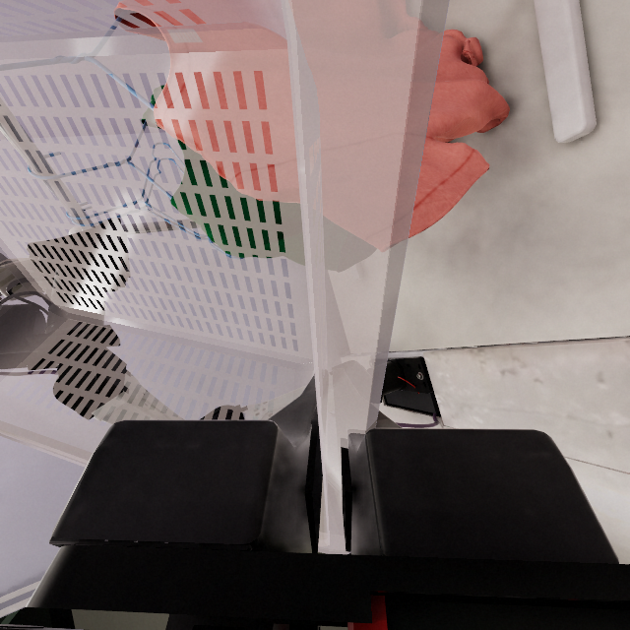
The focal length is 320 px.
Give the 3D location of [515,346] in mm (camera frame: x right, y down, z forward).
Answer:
(264, 42, 420)

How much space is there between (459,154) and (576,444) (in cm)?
35.6

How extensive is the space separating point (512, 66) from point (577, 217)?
7.23 inches

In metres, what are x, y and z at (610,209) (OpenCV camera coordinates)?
(0.281, -0.100, 0.302)

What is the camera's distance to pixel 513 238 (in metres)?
0.398

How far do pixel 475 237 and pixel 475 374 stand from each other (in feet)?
0.675

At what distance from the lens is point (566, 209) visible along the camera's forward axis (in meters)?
0.337

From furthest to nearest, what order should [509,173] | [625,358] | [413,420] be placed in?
1. [413,420]
2. [509,173]
3. [625,358]

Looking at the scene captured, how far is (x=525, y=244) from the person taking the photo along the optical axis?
0.386m

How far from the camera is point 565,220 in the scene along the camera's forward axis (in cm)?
34.0

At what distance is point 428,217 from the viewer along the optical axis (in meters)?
0.252

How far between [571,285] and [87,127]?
106.7 cm

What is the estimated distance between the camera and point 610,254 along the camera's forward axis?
12.22 inches

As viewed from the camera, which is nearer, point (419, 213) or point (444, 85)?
point (419, 213)

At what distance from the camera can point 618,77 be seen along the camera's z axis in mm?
277

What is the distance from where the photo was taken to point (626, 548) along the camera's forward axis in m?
0.345

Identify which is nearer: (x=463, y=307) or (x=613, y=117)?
(x=613, y=117)

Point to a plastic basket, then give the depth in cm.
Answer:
(355, 200), 3.7 cm
